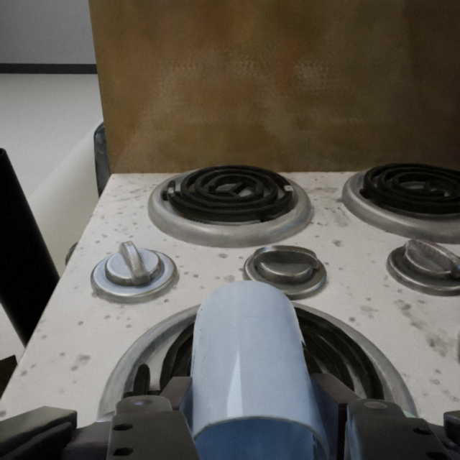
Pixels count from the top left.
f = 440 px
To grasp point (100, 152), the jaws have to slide left.
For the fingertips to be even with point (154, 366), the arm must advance seven centimetres.
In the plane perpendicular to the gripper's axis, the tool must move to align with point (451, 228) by fifteen centimetres to the right and eight centimetres up.
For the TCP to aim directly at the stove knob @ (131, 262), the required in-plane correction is six centimetres to the left and five centimetres up.
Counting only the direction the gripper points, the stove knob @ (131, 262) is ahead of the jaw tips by twelve centimetres.
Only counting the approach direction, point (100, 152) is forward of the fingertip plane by thirty-one centimetres.
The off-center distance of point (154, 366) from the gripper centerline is four centimetres to the left.
